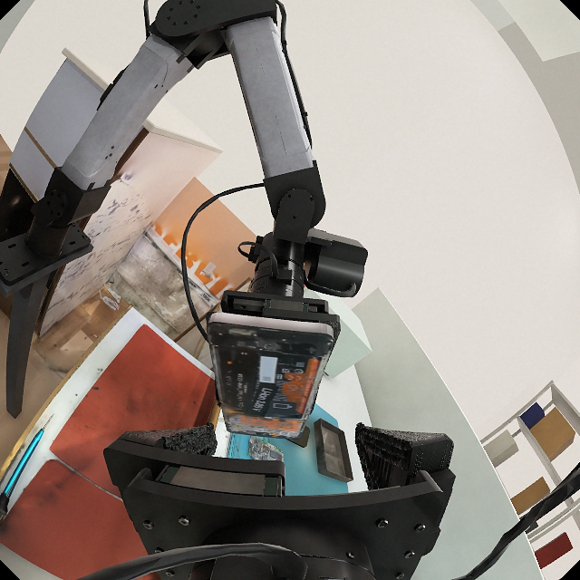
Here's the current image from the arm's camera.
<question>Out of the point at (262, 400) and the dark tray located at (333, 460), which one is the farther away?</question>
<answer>The dark tray located at (333, 460)</answer>
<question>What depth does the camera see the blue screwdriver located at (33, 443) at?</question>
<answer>About 5.9 inches</answer>
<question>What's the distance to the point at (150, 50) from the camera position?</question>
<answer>About 7.2 inches</answer>
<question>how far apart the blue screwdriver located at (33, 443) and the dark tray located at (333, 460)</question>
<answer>About 18.8 inches</answer>
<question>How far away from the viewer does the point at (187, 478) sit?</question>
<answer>About 2.7 inches</answer>
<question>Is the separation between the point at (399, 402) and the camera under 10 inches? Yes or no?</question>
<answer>No</answer>
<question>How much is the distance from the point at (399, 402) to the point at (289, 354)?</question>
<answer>About 26.7 inches</answer>
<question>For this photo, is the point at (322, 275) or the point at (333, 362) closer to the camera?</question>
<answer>The point at (322, 275)</answer>
